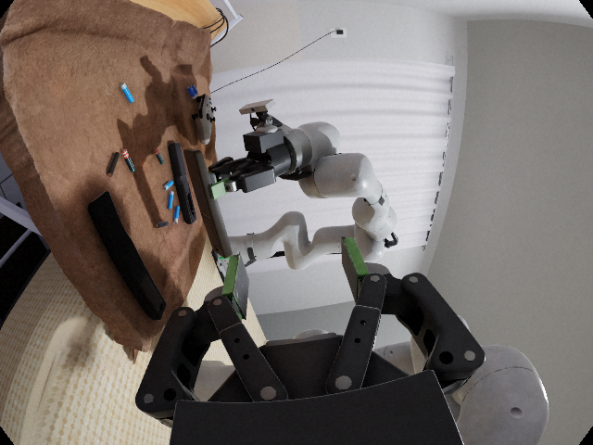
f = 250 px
* **the black tv remote located at <109, 223> or the black remote control located at <179, 180> farther away:** the black remote control
* **the white game controller located at <205, 118> observed depth:** 0.614 m
* **camera-to-pixel <176, 388> distance:** 0.073 m
* **which nearer pixel <72, 237> or pixel <165, 354>:** pixel <165, 354>
* **camera-to-pixel <77, 323> distance:** 0.270 m
* **depth at pixel <104, 60>:** 0.255 m
* **pixel <245, 288> depth (from camera):** 0.147 m
* **pixel <110, 100> depth:** 0.292 m
